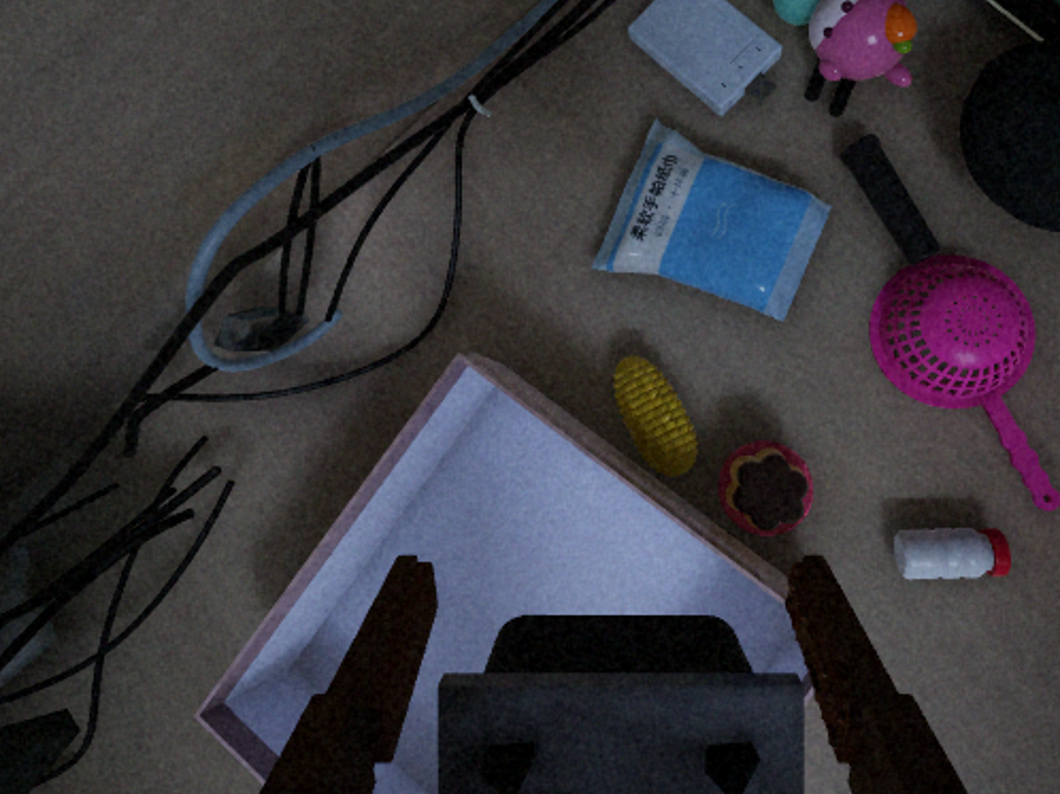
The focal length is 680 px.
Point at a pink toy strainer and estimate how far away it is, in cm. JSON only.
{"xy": [990, 401], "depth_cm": 32.2}
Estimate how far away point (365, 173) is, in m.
0.32
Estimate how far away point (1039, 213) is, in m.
0.30
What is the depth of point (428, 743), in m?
0.34
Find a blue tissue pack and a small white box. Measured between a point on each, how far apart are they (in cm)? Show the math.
Blue tissue pack: at (733, 245), depth ≈ 32.5 cm
Small white box: at (675, 28), depth ≈ 36.2 cm
Gap across the image ≈ 12.4 cm
Depth gap = 36.2 - 32.5 = 3.7 cm
Distance = √(gap across the image² + depth gap²) = √(12.4² + 3.7²) = 12.9 cm
